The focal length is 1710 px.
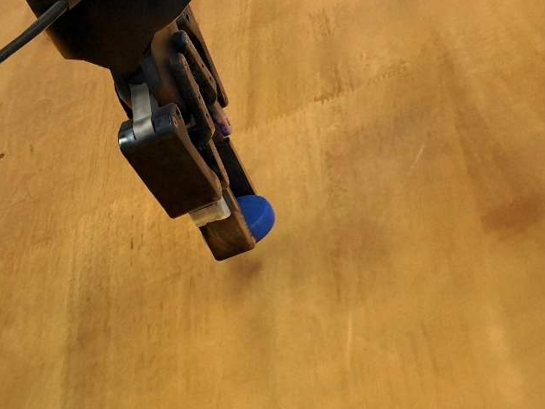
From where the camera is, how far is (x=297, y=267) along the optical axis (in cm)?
86.0

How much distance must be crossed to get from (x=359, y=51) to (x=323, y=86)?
3.8 centimetres

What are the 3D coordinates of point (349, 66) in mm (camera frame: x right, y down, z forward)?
(46, -82, 1028)

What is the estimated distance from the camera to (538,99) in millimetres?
900

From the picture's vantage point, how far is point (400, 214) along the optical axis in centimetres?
86.1

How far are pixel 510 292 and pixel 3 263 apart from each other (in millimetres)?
354

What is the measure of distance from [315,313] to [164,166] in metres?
0.106

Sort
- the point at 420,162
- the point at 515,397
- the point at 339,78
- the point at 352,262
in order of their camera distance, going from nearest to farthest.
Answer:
the point at 515,397
the point at 352,262
the point at 420,162
the point at 339,78

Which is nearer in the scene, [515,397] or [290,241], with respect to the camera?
[515,397]

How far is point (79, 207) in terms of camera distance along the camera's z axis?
3.348 ft

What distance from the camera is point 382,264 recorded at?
0.829 m

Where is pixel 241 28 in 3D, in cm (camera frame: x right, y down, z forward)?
(-2.0, -11.8, 114.7)

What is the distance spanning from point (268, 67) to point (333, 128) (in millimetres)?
119

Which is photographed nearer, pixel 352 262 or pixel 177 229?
pixel 352 262

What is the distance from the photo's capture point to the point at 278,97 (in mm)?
1033

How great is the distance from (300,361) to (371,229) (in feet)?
0.330

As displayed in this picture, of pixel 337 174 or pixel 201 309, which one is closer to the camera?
pixel 201 309

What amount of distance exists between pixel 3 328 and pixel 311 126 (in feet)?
0.684

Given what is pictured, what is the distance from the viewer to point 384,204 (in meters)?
0.875

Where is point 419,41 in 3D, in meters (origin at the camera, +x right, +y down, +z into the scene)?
(0.087, -0.096, 1.016)

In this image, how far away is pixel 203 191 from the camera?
2.601 feet

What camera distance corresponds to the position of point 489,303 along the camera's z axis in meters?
0.765

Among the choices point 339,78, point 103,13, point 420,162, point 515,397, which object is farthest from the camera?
point 339,78
